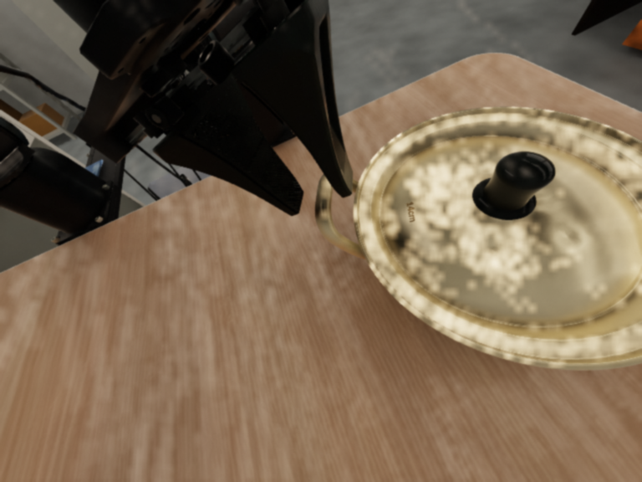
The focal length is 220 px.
1. What's the range from the camera to the point at <215, 389>?
about 18.0 cm
2. What's the range from the camera to the point at <617, 151>?
about 12.4 cm
3. What's the range from the camera to the gold pot lid at <529, 264>?
about 10.6 cm
4. What's the range from the camera to the point at <595, 199>?
about 11.3 cm
5. What's the range from the camera to the point at <448, 308>?
about 11.0 cm
6. What's the range from the camera to the point at <392, 229>?
about 13.8 cm
7. Compare the point at <197, 315> with the point at <474, 443>: which one is closer to the camera?
the point at <474, 443>
8. What distance is there between the gold pot lid at <529, 264> and the point at <617, 151>?
about 9.3 cm
